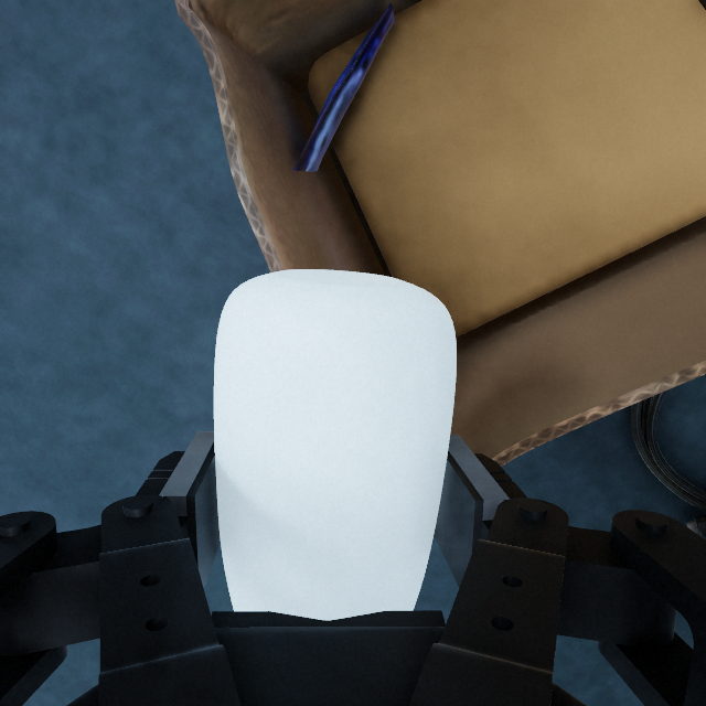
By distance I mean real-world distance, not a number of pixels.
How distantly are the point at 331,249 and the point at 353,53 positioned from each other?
8.0 centimetres

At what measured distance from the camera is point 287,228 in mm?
182

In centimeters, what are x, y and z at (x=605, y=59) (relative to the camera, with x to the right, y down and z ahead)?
(9.1, -10.6, 23.2)

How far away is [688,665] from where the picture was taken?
10.2cm

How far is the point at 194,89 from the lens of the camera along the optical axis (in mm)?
312

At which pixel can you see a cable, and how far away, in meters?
(650, 455), 0.327 meters

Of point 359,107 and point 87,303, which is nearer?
point 359,107

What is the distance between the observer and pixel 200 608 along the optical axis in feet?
0.248

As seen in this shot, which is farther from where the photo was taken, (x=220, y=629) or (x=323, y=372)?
(x=323, y=372)

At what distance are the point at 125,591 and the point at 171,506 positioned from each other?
0.032 m

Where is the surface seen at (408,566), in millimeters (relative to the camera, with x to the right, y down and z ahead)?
(11, 44, 132)

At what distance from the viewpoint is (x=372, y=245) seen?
316 mm

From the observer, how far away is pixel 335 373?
4.53 inches

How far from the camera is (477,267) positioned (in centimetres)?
25.4

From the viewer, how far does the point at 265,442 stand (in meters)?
0.122

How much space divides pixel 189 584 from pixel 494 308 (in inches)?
7.84

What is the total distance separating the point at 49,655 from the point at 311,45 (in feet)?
0.709

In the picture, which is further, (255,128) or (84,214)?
(84,214)
